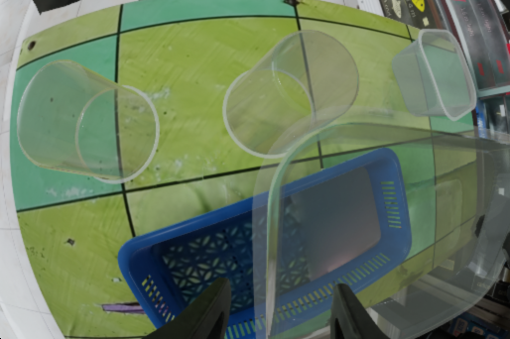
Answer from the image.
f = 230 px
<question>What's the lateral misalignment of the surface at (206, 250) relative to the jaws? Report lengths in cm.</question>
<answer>Looks like 8.9 cm to the left.</answer>
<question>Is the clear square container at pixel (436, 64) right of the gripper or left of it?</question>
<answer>right</answer>
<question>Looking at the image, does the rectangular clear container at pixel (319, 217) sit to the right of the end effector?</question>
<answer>yes</answer>
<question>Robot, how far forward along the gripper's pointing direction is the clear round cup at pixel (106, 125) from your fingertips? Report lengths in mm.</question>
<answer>That'd be 52 mm.</answer>
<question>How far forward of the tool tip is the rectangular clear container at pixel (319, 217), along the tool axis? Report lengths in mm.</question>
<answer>Around 31 mm forward.</answer>
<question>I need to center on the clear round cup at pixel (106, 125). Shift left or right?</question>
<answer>My answer: left.</answer>
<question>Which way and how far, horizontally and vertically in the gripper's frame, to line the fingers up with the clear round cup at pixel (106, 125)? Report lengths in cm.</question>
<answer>Go 11.9 cm to the left and 6.4 cm up.</answer>
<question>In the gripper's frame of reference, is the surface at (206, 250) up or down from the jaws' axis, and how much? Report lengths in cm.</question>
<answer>In the end effector's frame, the vertical correction needed to align with the surface at (206, 250) is 8.8 cm down.</answer>
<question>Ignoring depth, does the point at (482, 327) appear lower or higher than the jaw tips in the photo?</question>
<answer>The point at (482, 327) is lower in the photo.</answer>
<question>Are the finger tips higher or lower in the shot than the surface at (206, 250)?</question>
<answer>In the shot, the finger tips appear lower than the surface at (206, 250).</answer>
